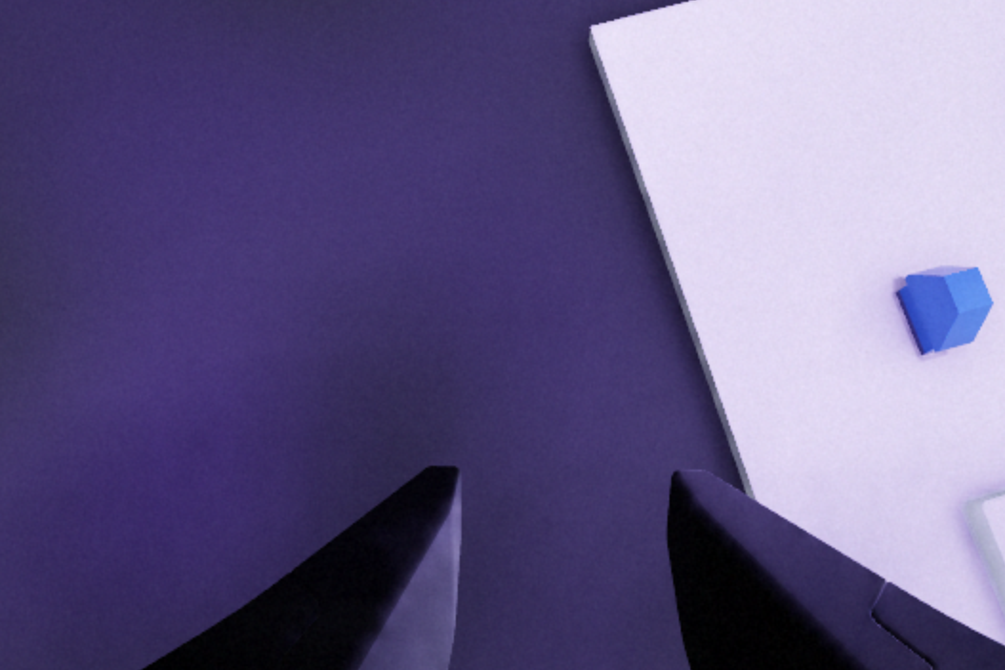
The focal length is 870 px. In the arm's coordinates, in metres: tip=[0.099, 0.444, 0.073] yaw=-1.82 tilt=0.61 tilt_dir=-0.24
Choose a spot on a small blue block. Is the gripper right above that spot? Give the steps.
Small blue block: pixel (952, 296)
Spot straight below the gripper: (536, 544)
Gap right in the image: about 0.098 m
Gap up in the image: about 0.059 m
Image right, in the arm's axes = (cos(yaw), sin(yaw)) = (cos(-1.82), sin(-1.82)) = (-0.247, -0.969)
Image up, in the arm's axes = (-sin(yaw), cos(yaw)) = (0.969, -0.247)
Move = gap right * image right + gap up * image up = 0.098 * (-0.247, -0.969) + 0.059 * (0.969, -0.247) = (0.033, -0.110) m
New position = tip + move = (0.099, 0.444) + (0.033, -0.110) = (0.132, 0.334) m
Length of the move = sqrt(0.033^2 + (-0.110)^2) = 0.115 m
Lined up (within 0.02 m)? 0.115 >= 0.02, so no
